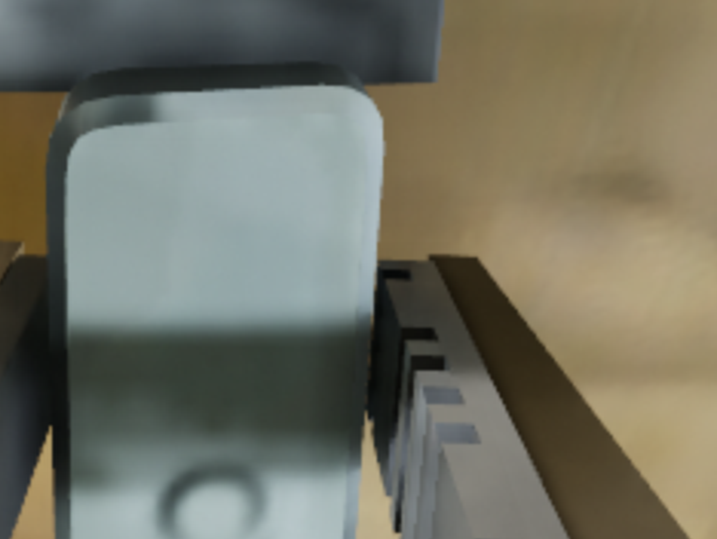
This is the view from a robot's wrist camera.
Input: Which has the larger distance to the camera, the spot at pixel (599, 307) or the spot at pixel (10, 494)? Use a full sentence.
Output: Comparing the spot at pixel (10, 494) and the spot at pixel (599, 307), the more distant object is the spot at pixel (599, 307).
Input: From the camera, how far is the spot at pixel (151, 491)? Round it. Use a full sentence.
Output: The spot at pixel (151, 491) lies at roughly 7 cm from the camera.
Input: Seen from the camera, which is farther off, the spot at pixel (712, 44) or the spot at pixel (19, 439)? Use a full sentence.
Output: Comparing the spot at pixel (712, 44) with the spot at pixel (19, 439), the object at greater depth is the spot at pixel (712, 44).
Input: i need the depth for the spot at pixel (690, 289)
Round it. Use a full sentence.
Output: The scene depth at the spot at pixel (690, 289) is 11 cm.
